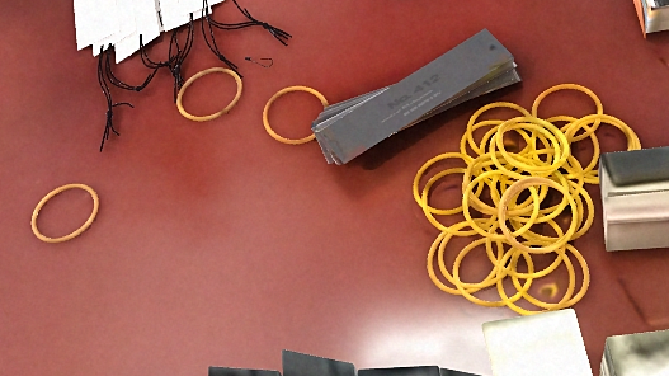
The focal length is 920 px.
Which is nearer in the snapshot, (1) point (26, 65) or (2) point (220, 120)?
(2) point (220, 120)

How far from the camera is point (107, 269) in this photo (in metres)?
0.598

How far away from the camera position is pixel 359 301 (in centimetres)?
55.2

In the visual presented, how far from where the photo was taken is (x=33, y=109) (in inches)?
26.82

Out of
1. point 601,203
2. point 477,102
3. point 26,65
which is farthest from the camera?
point 26,65

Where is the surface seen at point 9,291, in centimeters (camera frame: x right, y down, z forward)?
(-21.4, 6.8, 60.5)

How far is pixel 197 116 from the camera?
2.124 feet

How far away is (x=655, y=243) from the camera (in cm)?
52.6

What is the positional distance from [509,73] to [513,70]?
0.053ft

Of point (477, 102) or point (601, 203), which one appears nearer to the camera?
point (601, 203)

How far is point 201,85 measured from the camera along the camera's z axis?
0.661 meters

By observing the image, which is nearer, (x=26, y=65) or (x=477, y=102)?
(x=477, y=102)

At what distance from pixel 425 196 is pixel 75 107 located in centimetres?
27.6

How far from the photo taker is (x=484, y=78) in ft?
1.889

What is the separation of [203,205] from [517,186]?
20.6 centimetres

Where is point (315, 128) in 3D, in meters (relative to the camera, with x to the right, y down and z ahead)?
(-0.012, -0.038, 0.586)

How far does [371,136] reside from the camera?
1.868 feet

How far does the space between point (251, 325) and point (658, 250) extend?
243 millimetres

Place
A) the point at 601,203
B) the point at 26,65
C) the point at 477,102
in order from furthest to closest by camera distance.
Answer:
the point at 26,65
the point at 477,102
the point at 601,203

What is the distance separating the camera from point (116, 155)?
64.4 centimetres

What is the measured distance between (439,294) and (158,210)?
7.84 inches

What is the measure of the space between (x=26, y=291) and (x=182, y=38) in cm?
21.8

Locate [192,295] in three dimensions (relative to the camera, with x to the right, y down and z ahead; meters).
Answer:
(-0.089, 0.067, 0.576)
